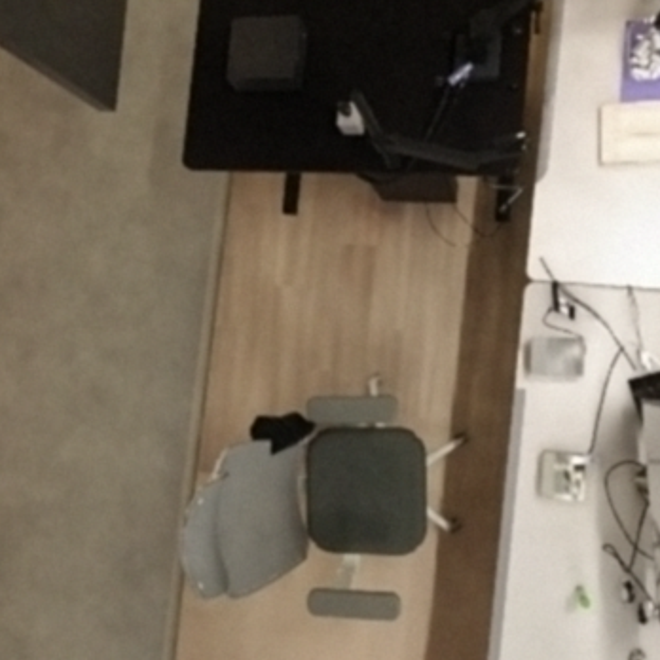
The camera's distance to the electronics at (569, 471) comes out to 1.5 m.
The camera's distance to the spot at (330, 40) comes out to 2.0 m.
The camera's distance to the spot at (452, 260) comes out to 2.5 m.
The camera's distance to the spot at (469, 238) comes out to 2.5 m.
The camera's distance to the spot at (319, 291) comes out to 2.7 m.
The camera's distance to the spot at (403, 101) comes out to 1.8 m.
